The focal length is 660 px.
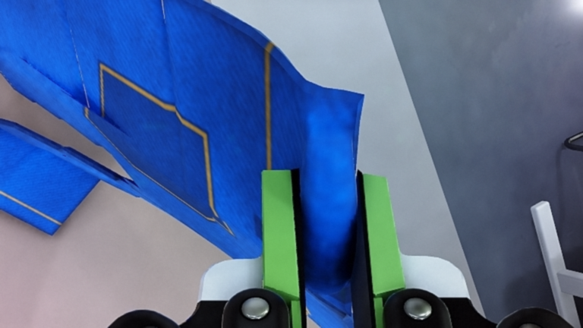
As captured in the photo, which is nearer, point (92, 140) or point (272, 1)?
point (92, 140)

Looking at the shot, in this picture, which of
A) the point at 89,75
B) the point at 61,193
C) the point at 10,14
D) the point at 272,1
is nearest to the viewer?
the point at 89,75

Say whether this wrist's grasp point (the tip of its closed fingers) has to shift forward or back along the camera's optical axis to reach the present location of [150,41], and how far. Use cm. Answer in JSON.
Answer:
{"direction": "forward", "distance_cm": 5.7}

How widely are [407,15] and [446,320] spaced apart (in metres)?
1.85

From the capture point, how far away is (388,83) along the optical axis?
1864 mm

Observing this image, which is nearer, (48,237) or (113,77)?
(113,77)

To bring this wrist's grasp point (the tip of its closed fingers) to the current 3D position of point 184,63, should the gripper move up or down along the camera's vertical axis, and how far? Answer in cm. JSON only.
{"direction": "up", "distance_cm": 4.1}

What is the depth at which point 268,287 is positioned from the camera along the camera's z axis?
0.12 m

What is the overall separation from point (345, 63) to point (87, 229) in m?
1.24

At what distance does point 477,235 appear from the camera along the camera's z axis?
2031 millimetres

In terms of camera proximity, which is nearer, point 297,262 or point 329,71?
point 297,262

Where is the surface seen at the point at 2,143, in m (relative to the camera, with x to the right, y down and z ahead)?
(-0.253, -0.018, 0.581)

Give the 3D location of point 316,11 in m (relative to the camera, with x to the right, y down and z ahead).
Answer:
(0.067, -0.406, 1.756)

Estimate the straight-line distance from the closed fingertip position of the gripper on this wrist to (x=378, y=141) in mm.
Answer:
1717

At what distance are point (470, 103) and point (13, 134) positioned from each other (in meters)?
1.63

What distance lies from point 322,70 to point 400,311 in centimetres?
167.9

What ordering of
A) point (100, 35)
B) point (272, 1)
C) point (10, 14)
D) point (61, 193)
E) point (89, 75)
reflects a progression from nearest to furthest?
point (100, 35) < point (89, 75) < point (10, 14) < point (61, 193) < point (272, 1)

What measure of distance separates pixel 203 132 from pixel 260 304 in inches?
4.07

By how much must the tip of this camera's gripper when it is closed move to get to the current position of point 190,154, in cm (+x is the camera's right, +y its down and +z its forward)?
(-4.2, -1.3, 6.5)

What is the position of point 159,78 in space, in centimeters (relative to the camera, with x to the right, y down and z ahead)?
(-4.5, -2.9, 22.3)

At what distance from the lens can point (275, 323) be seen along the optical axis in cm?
11.5

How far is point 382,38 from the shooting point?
1.85 metres

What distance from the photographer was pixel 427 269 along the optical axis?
5.17 inches

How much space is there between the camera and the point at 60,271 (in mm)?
656

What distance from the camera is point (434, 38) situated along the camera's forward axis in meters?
1.93

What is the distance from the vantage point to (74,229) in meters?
0.66

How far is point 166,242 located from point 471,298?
153.3cm
